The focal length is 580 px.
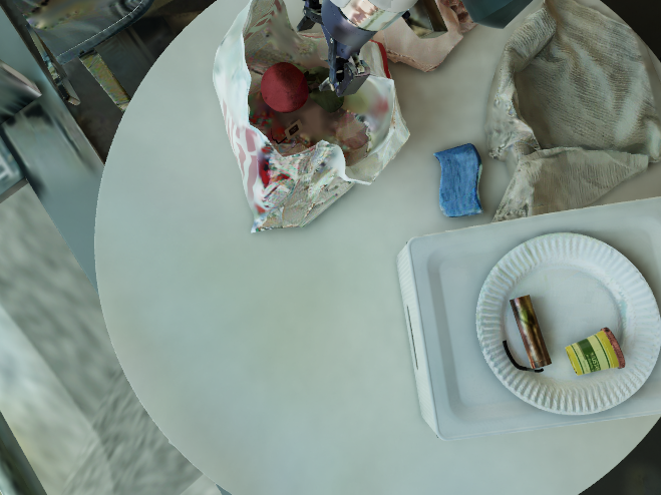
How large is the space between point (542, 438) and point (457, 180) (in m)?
0.414

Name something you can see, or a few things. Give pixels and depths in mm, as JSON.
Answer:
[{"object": "small bronze torch", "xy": [527, 314], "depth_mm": 715}, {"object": "blue kitchen sponge", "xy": [460, 168], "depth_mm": 916}, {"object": "crumpled grey towel", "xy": [566, 118], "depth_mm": 916}, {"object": "small yellow tub", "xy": [579, 353], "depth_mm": 691}]

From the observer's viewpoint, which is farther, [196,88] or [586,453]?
[196,88]

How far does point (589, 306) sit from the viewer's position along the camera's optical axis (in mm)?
733

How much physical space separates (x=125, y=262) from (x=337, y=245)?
0.361 metres

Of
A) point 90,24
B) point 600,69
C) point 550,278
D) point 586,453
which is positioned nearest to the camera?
point 550,278

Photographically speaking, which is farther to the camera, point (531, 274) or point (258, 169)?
point (258, 169)

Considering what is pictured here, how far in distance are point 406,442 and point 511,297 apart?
0.298 m

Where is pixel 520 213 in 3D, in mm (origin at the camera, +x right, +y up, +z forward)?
(290, 51, 880)

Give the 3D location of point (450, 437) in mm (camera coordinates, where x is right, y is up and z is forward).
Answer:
(152, -240, 727)

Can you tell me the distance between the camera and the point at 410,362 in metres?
0.903

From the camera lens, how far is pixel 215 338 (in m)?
0.948

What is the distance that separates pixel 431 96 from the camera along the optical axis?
96.0 centimetres

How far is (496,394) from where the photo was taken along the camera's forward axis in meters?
0.733

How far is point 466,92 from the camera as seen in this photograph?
954 millimetres

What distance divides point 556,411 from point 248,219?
55.1 cm

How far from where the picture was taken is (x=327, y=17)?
2.291ft

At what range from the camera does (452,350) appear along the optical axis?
747mm
